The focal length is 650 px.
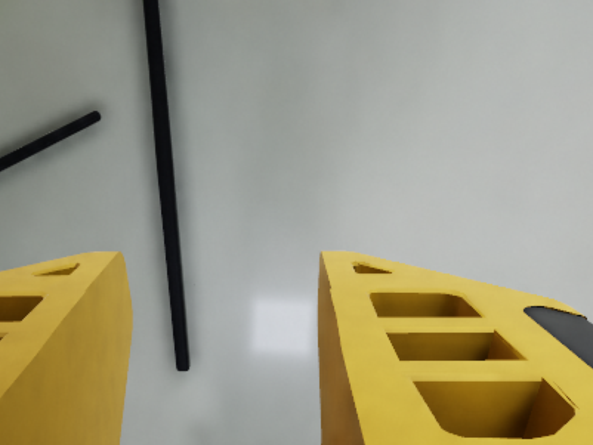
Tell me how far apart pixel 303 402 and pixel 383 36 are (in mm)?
184

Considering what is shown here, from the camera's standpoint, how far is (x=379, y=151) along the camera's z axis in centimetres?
26.5

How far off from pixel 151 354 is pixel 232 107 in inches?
5.18

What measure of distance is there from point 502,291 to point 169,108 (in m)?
0.202

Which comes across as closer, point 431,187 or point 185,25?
point 185,25

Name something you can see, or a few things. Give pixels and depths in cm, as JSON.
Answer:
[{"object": "black chopstick", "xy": [51, 138], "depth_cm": 25.3}]

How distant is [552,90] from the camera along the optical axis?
0.835 ft

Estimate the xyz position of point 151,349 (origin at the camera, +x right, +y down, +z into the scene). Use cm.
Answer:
(-7.1, 6.2, 31.0)

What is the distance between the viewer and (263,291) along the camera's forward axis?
0.970 ft

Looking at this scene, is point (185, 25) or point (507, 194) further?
point (507, 194)

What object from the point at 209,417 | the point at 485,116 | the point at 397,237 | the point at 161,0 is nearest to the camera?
the point at 161,0

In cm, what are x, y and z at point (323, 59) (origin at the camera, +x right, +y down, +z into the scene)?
(1.0, -6.1, 24.7)

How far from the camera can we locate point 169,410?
0.329 meters

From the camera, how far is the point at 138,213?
0.905 feet

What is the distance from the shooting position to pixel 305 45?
244mm

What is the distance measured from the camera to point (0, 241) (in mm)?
281

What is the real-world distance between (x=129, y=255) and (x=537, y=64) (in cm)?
18.4

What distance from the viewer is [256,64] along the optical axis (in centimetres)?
24.7
